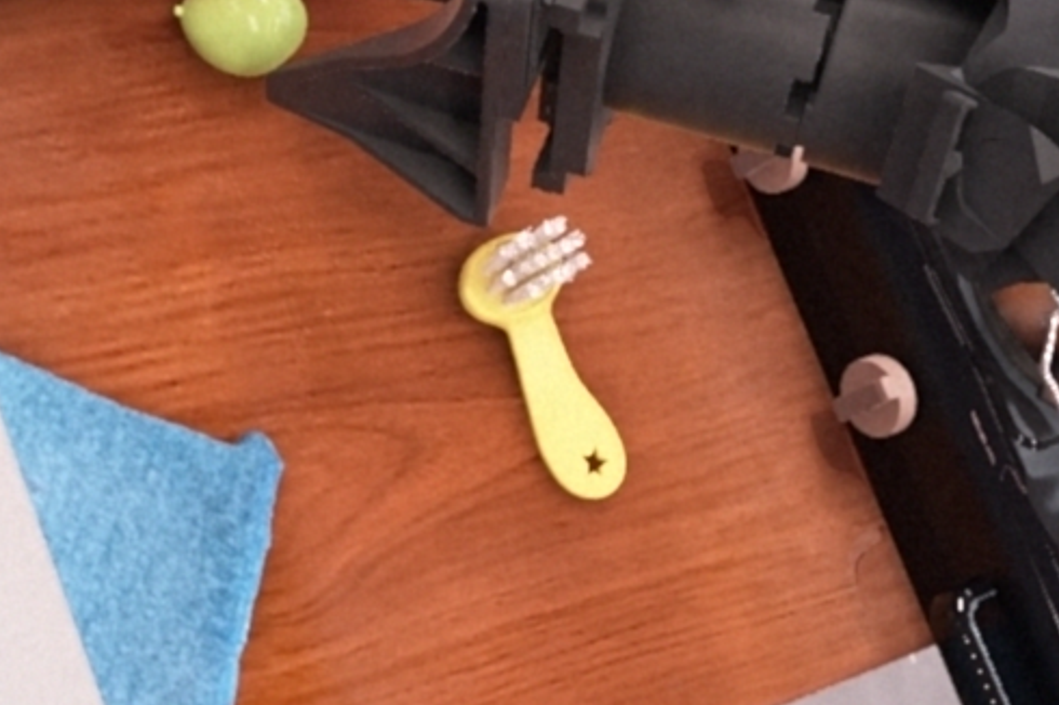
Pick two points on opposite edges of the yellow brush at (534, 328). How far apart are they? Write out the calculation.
True size: about 8.4 cm
Edges: (516, 233), (567, 490)
Size in the image = sqrt((567 - 516)^2 + (490 - 233)^2) = 262 px
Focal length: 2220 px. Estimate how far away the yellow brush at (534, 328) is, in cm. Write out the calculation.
Distance = focal length * true size / size in the image = 2220 * 8.4 / 262 = 71.2 cm
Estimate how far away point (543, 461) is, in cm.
71.5
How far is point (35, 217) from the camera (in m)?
0.66
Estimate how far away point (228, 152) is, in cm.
70.1
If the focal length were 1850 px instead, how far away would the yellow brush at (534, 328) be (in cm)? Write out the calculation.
Distance = focal length * true size / size in the image = 1850 * 8.4 / 262 = 59.3 cm
